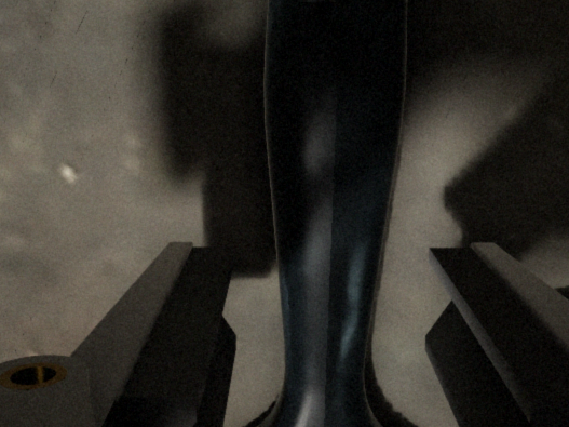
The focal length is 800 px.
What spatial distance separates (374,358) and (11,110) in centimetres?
8.9

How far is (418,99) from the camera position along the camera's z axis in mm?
152

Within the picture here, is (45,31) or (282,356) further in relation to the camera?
(282,356)

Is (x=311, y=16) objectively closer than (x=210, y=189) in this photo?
Yes

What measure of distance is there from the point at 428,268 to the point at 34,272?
0.081 m

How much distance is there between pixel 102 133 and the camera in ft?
0.506

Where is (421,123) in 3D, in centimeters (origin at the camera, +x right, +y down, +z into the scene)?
(2.6, -1.7, 15.3)

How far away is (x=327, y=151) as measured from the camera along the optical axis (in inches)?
5.54

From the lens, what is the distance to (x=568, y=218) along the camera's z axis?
0.523 ft

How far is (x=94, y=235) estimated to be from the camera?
6.34 inches

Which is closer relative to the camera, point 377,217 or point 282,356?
point 377,217

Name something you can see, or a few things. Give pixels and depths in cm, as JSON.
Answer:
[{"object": "dark blue handled paintbrush", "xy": [354, 90], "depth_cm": 13.7}]

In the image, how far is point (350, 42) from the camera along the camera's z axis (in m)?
0.135

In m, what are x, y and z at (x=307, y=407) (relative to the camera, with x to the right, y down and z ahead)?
(0.005, 0.039, 0.158)

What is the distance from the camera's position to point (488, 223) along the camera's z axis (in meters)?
0.160

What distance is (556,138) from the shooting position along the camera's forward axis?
154 mm

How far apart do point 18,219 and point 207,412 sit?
0.234 feet

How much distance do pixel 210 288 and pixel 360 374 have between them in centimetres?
5.3
